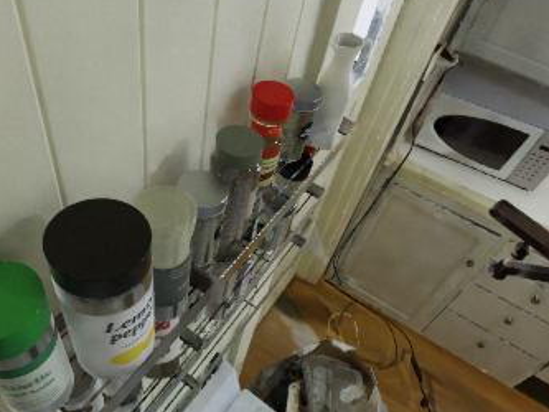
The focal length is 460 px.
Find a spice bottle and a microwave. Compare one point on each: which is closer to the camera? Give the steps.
Spice bottle: at (239, 165), depth ≈ 39.0 cm
Microwave: at (472, 124), depth ≈ 168.1 cm
Comparison: 39.0 < 168.1
Closer to the camera: spice bottle
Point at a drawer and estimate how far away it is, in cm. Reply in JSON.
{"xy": [539, 337], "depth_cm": 192.2}
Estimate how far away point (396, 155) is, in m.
1.800
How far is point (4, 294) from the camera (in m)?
0.259
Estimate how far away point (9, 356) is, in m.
0.258
